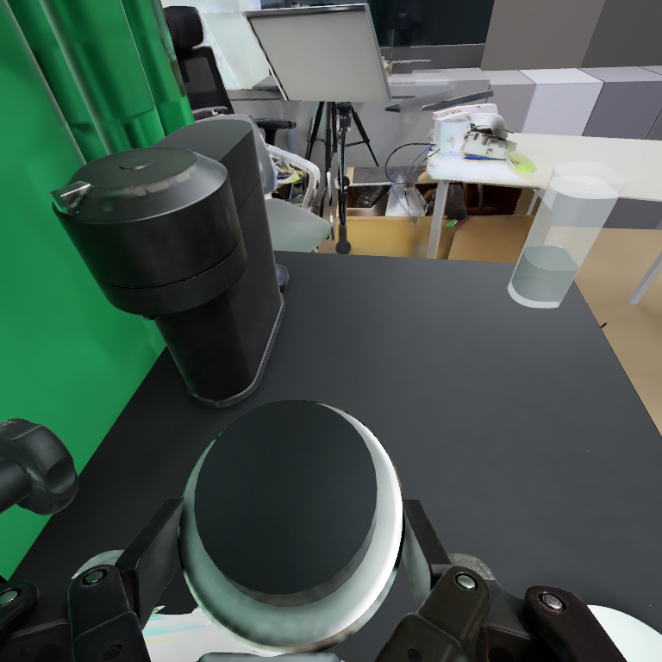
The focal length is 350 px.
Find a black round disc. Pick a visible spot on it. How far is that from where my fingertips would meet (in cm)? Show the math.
Where the fingertips would meet: pixel (295, 502), depth ≈ 15.0 cm
Black round disc: pixel (252, 556), depth ≈ 10.4 cm
Ahead = object depth − fingertip depth = 10.4 − 15.0 = -4.6 cm
Right of the fingertips ≈ -1.0 cm
Down from the fingertips ≈ -0.6 cm
Distance = √(ahead² + right² + down²) = √((-4.6)² + (-1.0)² + (-0.6)²) = 4.7 cm
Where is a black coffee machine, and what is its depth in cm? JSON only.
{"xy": [193, 259], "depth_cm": 30.3}
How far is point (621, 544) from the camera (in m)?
0.348
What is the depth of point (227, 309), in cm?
39.7
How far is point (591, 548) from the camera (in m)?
0.347
